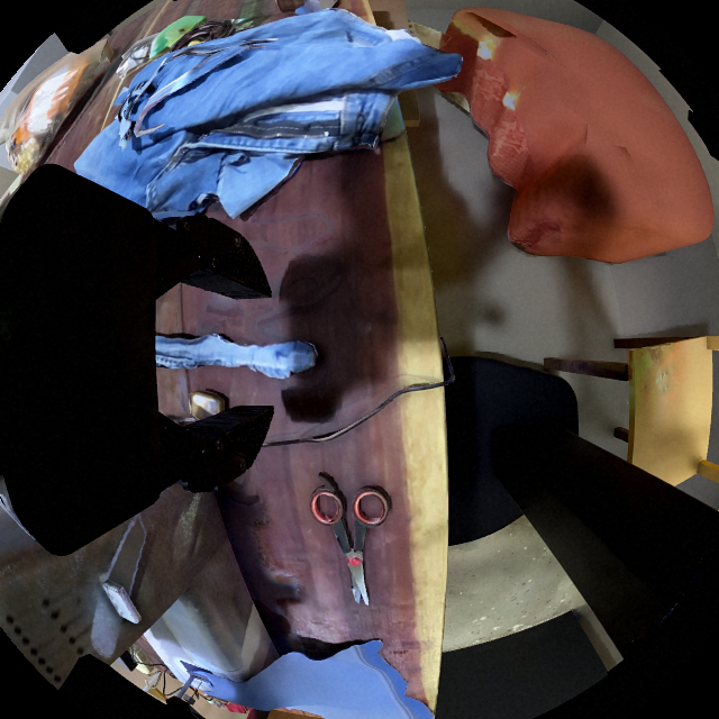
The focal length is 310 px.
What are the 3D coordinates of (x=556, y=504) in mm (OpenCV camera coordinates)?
(316, 233, 386)

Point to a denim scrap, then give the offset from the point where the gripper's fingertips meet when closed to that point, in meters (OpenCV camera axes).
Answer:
(124, 137), offset (-0.170, -0.217, -0.005)

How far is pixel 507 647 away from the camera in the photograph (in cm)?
94.0

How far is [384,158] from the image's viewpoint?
0.221m

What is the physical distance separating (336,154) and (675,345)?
0.887 meters

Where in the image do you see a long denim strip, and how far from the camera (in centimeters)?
(273, 357), 23.3 centimeters

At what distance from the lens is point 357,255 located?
0.744 ft

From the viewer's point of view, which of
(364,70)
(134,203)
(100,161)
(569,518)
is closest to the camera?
(134,203)

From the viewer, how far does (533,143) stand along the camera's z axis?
673 millimetres

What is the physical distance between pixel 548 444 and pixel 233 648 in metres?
0.653

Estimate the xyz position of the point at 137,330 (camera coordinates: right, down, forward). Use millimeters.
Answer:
(-56, -7, 63)

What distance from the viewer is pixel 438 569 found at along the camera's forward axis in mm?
230

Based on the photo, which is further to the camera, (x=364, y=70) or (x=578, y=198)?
(x=578, y=198)

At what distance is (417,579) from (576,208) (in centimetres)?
83.5

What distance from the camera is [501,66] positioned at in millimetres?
603

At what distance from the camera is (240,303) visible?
239 millimetres

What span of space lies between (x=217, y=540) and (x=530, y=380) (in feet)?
2.609

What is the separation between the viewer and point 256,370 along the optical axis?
23.6 centimetres

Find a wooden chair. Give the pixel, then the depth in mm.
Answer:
(672,374), 498 mm

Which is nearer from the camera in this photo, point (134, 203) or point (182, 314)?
point (134, 203)
